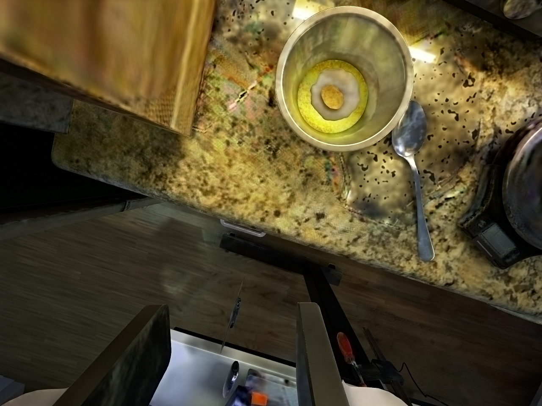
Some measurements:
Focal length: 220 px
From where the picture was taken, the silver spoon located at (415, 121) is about twenty-seven centimetres away.
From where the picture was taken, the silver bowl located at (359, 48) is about twenty-five centimetres away.
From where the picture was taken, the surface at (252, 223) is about thirty centimetres away.
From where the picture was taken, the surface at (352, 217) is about twenty-nine centimetres away.
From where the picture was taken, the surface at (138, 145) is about twenty-nine centimetres away.
